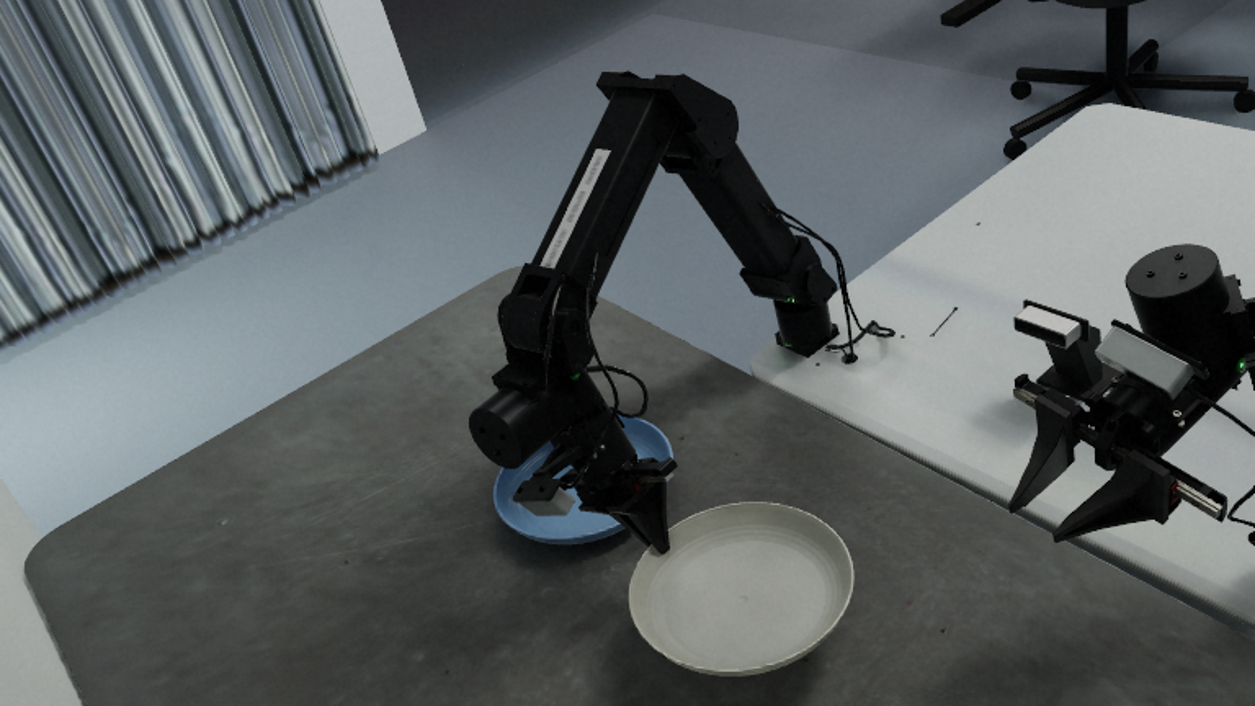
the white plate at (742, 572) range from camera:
106.2cm
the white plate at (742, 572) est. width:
19.6cm
